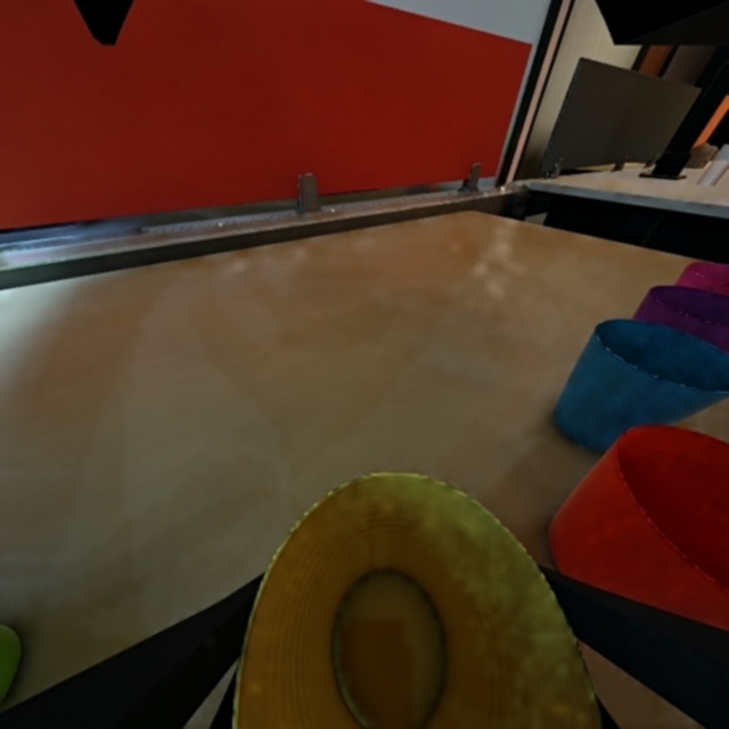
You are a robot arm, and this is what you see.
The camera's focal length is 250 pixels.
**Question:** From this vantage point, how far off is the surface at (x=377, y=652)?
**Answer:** 11.1 centimetres

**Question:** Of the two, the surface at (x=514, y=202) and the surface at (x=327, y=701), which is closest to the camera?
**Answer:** the surface at (x=327, y=701)

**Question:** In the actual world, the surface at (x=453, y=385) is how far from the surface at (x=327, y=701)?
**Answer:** 22.4 centimetres

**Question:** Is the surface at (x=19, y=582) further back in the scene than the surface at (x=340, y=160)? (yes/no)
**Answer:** no

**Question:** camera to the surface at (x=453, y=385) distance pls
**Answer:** 26.1 centimetres

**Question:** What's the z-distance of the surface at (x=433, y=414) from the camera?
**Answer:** 23.4 centimetres

